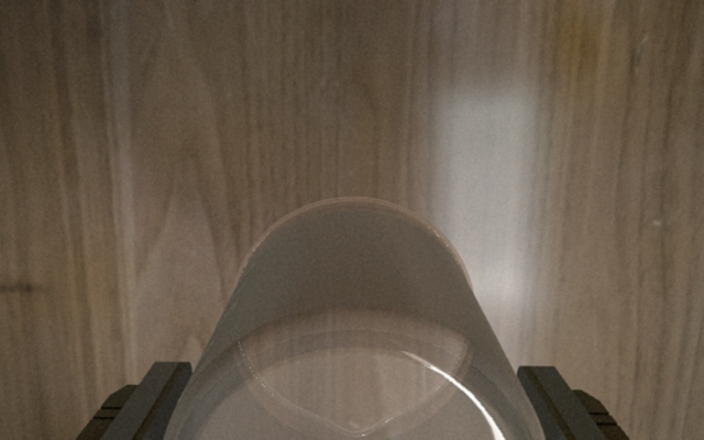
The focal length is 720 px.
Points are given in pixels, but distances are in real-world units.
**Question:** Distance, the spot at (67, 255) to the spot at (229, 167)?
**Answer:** About 72mm apart.

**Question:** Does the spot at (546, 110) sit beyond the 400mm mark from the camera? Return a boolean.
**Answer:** false

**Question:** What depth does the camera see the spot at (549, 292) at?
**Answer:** About 285mm from the camera.

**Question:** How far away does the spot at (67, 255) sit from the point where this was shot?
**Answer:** 277mm, roughly.

